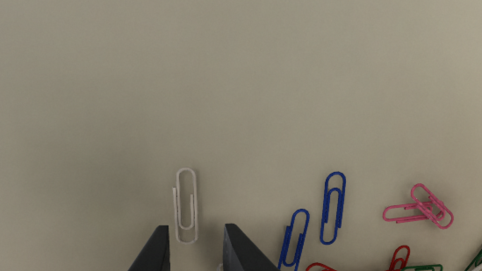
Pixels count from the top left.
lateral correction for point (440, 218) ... right
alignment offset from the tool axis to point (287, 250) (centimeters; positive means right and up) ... 3, -1
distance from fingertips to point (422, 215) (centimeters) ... 8
